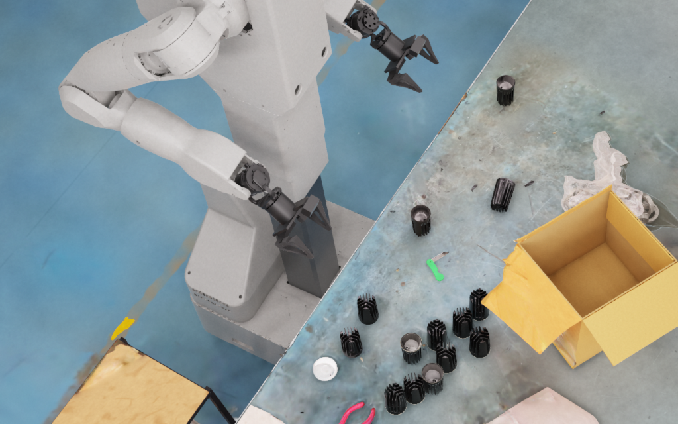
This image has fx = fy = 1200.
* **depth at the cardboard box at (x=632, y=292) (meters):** 2.55
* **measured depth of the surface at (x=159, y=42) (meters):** 2.37
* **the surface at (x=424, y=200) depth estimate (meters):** 3.02
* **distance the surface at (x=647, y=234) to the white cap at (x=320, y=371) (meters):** 0.81
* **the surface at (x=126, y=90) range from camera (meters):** 2.72
